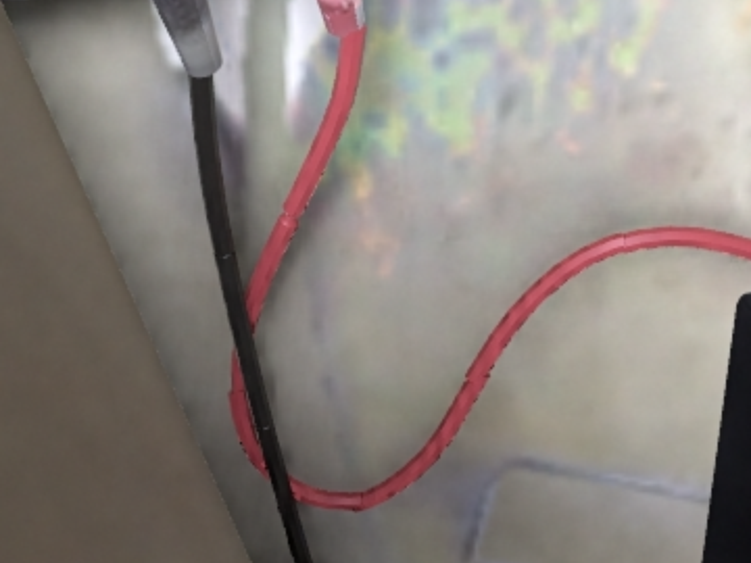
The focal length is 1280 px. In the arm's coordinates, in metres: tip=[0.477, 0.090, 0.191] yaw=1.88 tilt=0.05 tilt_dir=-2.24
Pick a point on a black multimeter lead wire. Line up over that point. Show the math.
Black multimeter lead wire: at (261, 420)
Spot straight below the gripper: (355, 81)
Offset right in the picture: about -0.018 m
Offset up in the picture: about -0.062 m
Picture right, in the arm's axes = (cos(yaw), sin(yaw)) = (cos(1.88), sin(1.88)) = (-0.304, 0.953)
Picture up, in the arm's axes = (-sin(yaw), cos(yaw)) = (-0.953, -0.304)
Move = offset right * picture right + offset up * picture up = -0.018 * (-0.304, 0.953) + (-0.062) * (-0.953, -0.304) = (0.065, 0.002) m
Target = tip + move = (0.477, 0.090) + (0.065, 0.002) = (0.542, 0.092) m
Distance to move = sqrt(0.065^2 + 0.002^2) = 0.065 m
Lined up before moving (within 0.02 m)? 0.065 >= 0.02, so no
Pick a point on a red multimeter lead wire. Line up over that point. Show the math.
Red multimeter lead wire: at (453, 418)
Spot straight below the gripper: (355, 81)
Offset right in the picture: about 0.018 m
Offset up in the picture: about -0.063 m
Picture right, in the arm's axes = (cos(yaw), sin(yaw)) = (cos(1.88), sin(1.88)) = (-0.304, 0.953)
Picture up, in the arm's axes = (-sin(yaw), cos(yaw)) = (-0.953, -0.304)
Move = offset right * picture right + offset up * picture up = 0.018 * (-0.304, 0.953) + (-0.063) * (-0.953, -0.304) = (0.055, 0.036) m
Target = tip + move = (0.477, 0.090) + (0.055, 0.036) = (0.532, 0.126) m
Distance to move = sqrt(0.055^2 + 0.036^2) = 0.066 m
Lined up before moving (within 0.02 m)? 0.066 >= 0.02, so no
